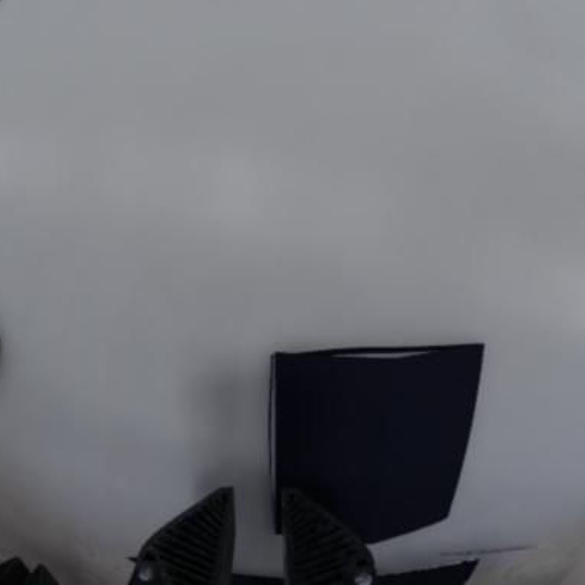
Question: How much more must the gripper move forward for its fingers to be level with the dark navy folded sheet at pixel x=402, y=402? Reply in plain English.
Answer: Along the gripper's pointing direction, the dark navy folded sheet lies ahead of the fingertips by 1.9 cm.

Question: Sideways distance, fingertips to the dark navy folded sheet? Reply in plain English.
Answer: To line the gripper up with the dark navy folded sheet, it needs to move 5.3 cm right.

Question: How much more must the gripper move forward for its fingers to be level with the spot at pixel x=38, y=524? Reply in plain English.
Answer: The gripper's remaining advance to be level with the spot at pixel x=38, y=524 is 5.2 cm.

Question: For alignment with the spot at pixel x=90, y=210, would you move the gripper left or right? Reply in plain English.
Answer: From the hand's current position, the spot at pixel x=90, y=210 is to the left.

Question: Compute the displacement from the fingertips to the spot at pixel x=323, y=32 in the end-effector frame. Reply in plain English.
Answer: The TCP reaches the spot at pixel x=323, y=32 after a tool-frame translation of 2.3 cm right, 19.9 cm up and 3.5 cm forward.

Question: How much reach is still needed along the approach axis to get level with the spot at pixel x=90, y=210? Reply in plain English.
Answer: The gripper's remaining advance to be level with the spot at pixel x=90, y=210 is 4.4 cm.

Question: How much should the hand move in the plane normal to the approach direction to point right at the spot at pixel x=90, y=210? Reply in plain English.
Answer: The sideways and vertical offset from the gripper's axis to the spot at pixel x=90, y=210 is 8.5 cm left and 11.7 cm up.

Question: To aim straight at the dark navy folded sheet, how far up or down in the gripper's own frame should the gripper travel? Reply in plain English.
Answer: In the wrist view, the vertical jog that puts the tool tip in line with the dark navy folded sheet is 3.6 cm up.

